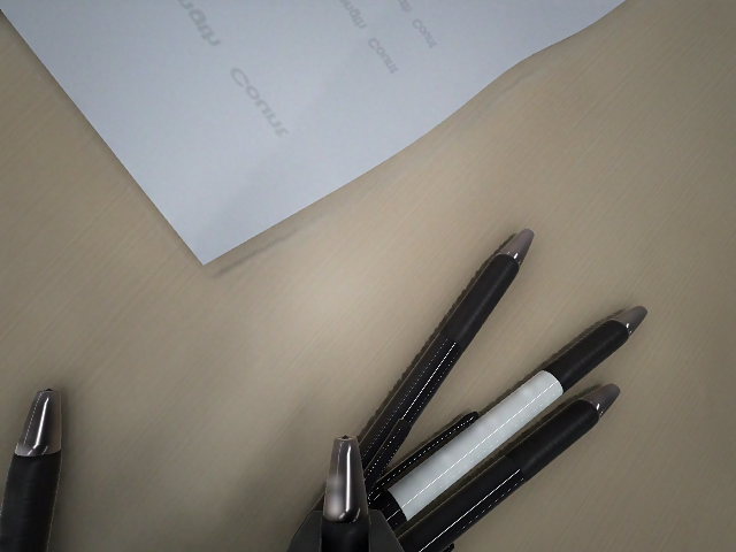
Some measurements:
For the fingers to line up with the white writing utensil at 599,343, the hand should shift 9 cm right.
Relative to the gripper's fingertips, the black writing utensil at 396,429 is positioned 1 cm right, 1 cm up and 3 cm forward.
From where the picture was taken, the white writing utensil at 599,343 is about 16 cm away.
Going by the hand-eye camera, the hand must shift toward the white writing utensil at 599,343 up.
